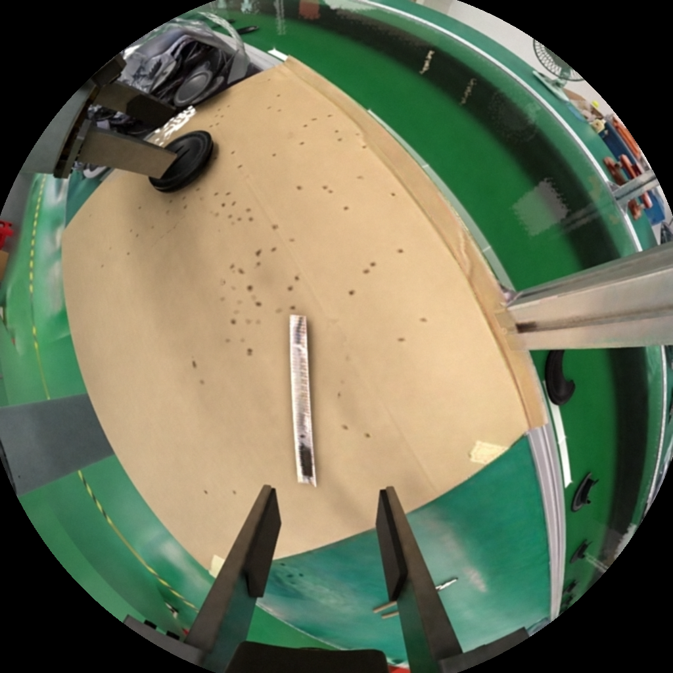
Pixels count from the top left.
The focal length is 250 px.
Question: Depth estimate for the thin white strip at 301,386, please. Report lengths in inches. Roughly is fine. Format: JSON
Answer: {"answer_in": 7}

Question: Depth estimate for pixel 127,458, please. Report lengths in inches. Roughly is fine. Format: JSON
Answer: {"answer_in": 7}

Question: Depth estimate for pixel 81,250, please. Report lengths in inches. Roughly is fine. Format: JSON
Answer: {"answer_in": 7}

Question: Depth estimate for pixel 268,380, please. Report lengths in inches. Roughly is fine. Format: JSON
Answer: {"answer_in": 7}

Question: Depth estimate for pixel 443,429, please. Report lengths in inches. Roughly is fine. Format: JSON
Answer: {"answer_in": 7}

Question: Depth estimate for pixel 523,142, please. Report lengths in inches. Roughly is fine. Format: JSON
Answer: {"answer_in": 10}

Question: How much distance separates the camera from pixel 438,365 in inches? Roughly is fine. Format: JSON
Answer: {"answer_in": 7}

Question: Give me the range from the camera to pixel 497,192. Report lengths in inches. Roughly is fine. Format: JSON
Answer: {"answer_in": 9}

